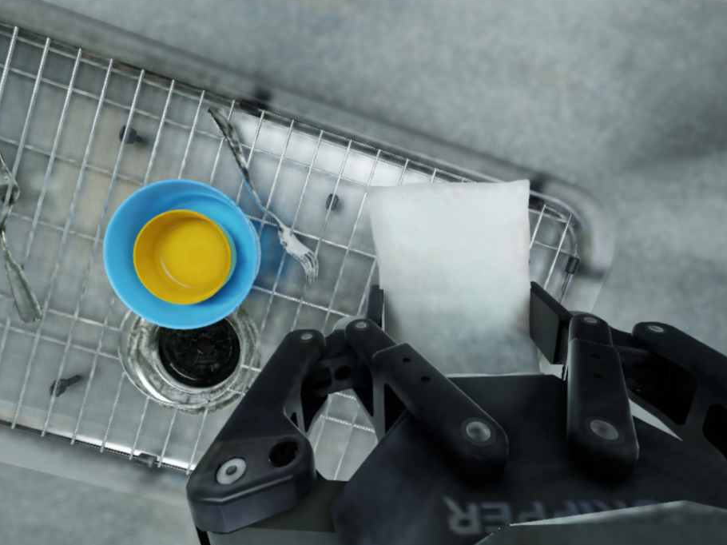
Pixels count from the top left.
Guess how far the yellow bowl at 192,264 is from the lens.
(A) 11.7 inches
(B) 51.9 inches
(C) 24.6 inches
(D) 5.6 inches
A
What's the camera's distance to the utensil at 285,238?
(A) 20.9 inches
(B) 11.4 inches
B
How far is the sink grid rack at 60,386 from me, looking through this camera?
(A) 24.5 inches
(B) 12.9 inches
B
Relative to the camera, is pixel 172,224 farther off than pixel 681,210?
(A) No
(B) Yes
B
